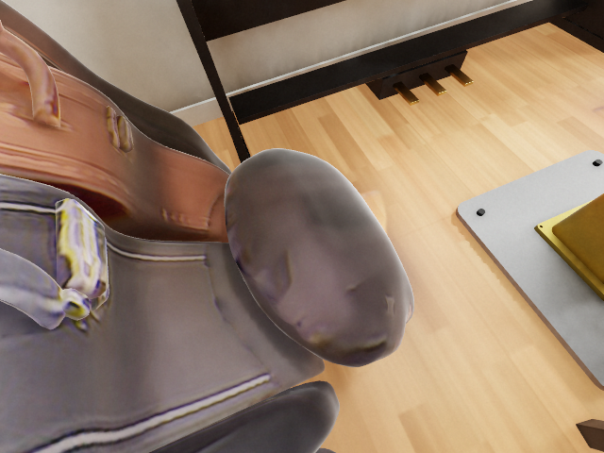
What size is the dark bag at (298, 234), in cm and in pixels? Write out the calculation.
Actual size ≈ 28.0 cm
Edges: (248, 158), (381, 358)
Size in pixels = √((381 − 248)² + (358 − 158)²) = 240 px
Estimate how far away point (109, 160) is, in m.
0.25
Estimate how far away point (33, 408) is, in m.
0.12
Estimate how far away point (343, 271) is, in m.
0.28
